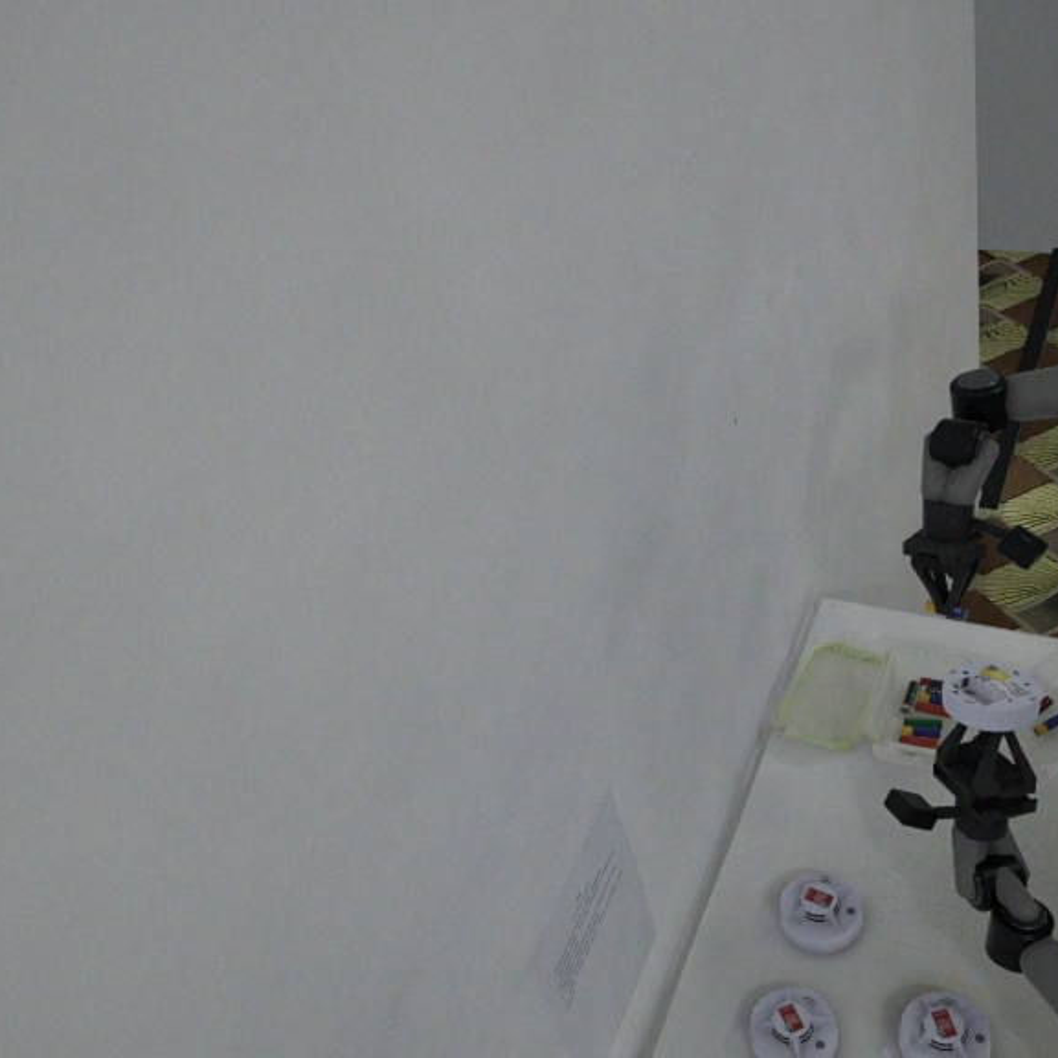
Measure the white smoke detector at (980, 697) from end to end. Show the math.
Actual span ≈ 9.6 cm
Endpoints: (942, 697), (1041, 697)
Span in pixels = 1041 - 942 = 99 px
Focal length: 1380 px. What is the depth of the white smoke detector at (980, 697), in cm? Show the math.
Distance from the camera = focal length × actual span / span in pixels = 1380 × 9.6 / 99 = 133.8 cm
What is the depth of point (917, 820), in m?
1.446
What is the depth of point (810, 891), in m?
1.649
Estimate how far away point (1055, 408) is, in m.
1.550
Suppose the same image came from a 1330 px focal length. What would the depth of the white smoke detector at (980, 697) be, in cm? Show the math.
Distance from the camera = focal length × actual span / span in pixels = 1330 × 9.6 / 99 = 129.0 cm
